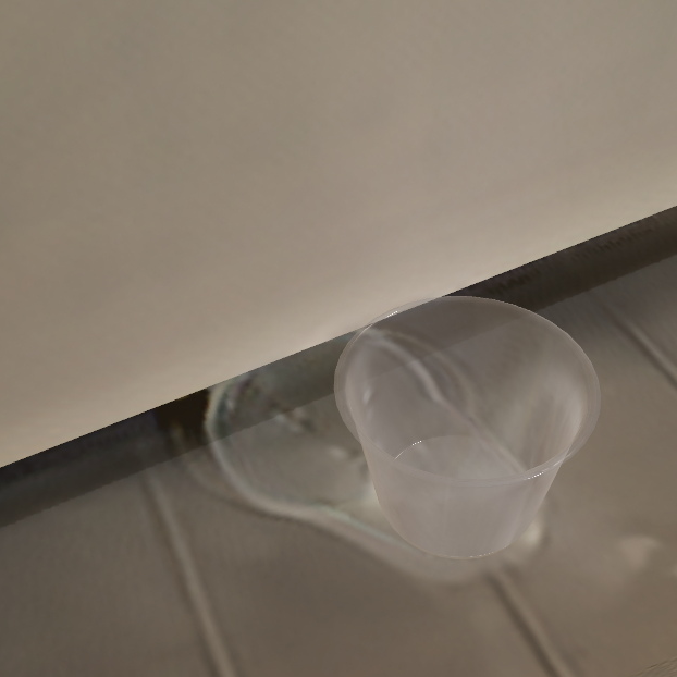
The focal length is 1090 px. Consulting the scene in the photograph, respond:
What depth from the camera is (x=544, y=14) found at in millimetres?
238

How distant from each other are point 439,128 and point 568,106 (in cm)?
3.7

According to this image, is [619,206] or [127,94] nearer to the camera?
[127,94]

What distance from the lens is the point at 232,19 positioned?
201mm

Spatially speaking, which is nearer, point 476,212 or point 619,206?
point 476,212

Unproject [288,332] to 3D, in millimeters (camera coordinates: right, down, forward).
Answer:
(-12, -2, 262)

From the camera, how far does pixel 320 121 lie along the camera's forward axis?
0.226 m

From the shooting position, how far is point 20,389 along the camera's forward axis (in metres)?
0.232

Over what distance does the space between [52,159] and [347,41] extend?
63 mm

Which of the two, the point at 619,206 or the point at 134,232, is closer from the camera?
the point at 134,232

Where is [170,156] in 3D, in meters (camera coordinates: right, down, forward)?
(-0.033, -0.036, 0.213)

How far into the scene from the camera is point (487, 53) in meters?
0.237

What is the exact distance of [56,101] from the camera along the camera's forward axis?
0.194 meters

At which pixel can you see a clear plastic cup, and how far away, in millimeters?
[452,420], 288 millimeters

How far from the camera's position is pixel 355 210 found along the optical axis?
0.813 feet

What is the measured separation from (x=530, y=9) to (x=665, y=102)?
61mm

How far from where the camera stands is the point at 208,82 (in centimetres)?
20.7
